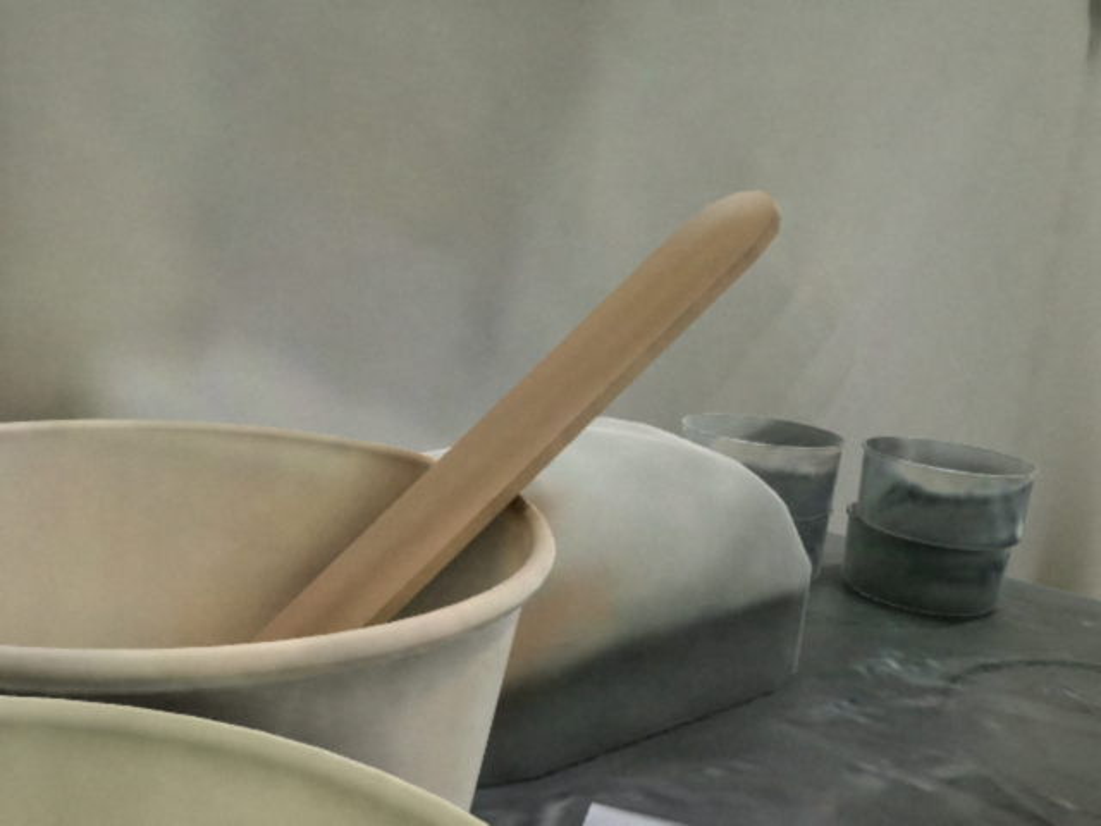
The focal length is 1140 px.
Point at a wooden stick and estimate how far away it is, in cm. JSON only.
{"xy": [694, 286], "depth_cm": 11.5}
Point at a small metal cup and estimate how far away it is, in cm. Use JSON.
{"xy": [936, 498], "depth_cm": 26.7}
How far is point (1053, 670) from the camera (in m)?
0.25
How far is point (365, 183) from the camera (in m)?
0.23
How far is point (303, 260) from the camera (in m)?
0.22
